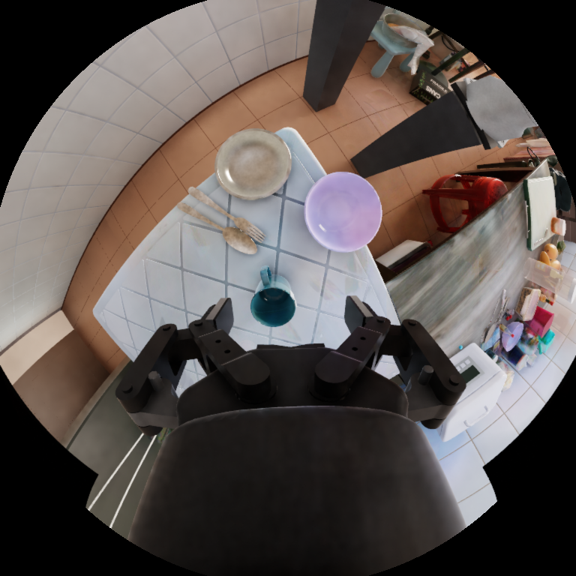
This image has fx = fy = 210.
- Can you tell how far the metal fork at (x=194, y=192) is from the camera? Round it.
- 37 centimetres.
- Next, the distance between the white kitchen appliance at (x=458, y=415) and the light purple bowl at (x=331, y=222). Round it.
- 70 centimetres.
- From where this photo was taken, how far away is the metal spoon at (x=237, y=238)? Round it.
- 41 centimetres.
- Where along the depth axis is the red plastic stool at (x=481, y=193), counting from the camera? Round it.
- 60 centimetres.
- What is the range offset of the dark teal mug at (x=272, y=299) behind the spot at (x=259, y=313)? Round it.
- 6 centimetres.
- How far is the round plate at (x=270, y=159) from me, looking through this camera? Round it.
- 36 centimetres.
